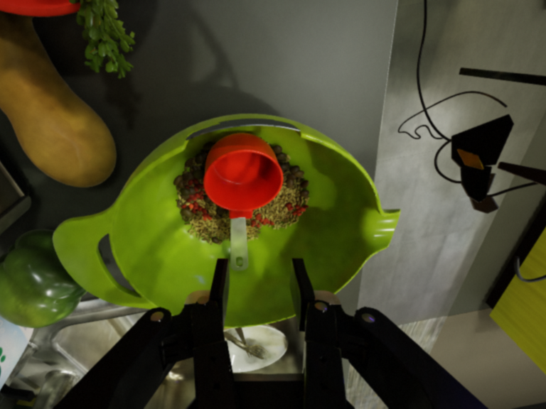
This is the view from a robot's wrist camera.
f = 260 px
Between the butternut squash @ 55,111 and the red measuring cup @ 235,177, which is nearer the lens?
Closer: the butternut squash
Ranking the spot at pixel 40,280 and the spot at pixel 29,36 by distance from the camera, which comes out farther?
The spot at pixel 40,280 is farther.
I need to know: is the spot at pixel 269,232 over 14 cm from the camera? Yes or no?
yes
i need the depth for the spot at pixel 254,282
Somewhere near 26.8 cm.
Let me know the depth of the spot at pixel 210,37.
18.5 cm, roughly.
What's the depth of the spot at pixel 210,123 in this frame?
I'd estimate 14.4 cm.
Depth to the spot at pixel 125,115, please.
The spot at pixel 125,115 sits about 20.1 cm away.
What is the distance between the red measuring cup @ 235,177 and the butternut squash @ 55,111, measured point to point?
It comes to 13.4 cm.
